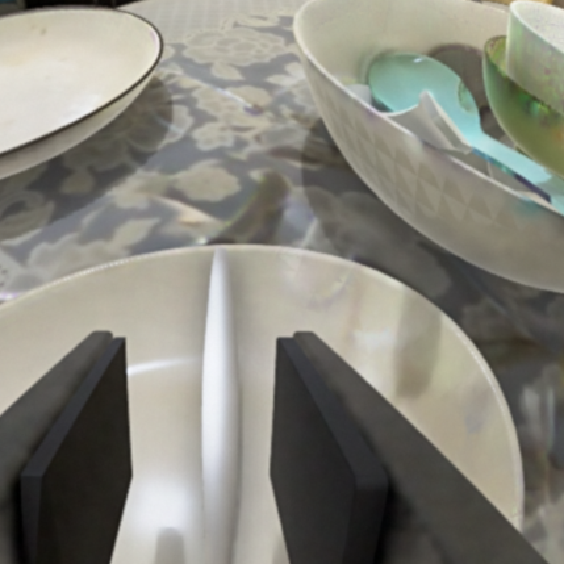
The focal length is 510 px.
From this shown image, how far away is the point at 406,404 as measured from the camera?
0.159 metres

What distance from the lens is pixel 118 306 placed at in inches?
6.44

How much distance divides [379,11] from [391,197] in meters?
0.156

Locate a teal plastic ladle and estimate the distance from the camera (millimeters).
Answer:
(396, 95), 269 millimeters

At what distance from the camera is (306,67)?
19.0 cm

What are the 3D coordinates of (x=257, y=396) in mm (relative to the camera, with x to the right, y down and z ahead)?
(-8, 37, 159)

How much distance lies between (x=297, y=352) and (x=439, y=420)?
94 millimetres

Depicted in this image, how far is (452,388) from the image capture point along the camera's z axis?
155mm

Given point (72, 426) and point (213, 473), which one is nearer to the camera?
point (72, 426)

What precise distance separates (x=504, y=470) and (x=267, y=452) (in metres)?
0.073

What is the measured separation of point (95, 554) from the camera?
0.053 m

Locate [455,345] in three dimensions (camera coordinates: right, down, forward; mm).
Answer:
(57, 19, 159)

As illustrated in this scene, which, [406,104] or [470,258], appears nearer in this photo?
[470,258]

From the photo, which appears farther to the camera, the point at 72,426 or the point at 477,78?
the point at 477,78

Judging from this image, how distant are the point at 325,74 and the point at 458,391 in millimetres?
117

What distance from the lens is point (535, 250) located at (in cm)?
15.6

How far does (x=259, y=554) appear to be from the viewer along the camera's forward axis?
0.415 ft

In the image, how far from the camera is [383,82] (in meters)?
0.271
